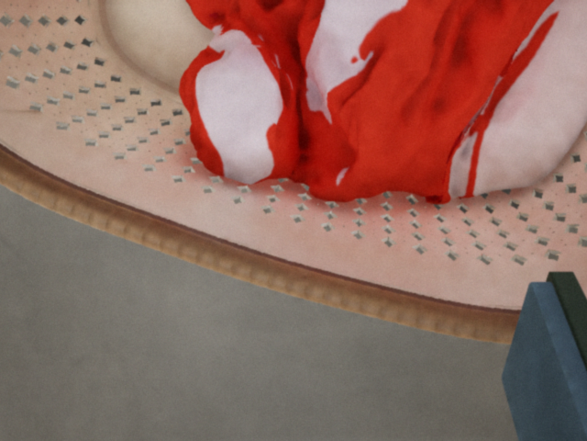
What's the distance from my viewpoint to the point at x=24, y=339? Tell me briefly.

About 43.2cm from the camera.

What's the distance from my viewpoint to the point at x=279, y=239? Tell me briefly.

About 27.0cm from the camera.

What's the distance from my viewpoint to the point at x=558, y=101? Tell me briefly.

About 34.2cm from the camera.

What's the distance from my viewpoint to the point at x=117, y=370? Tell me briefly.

About 43.1cm from the camera.

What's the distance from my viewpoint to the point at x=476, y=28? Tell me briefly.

About 29.9cm from the camera.

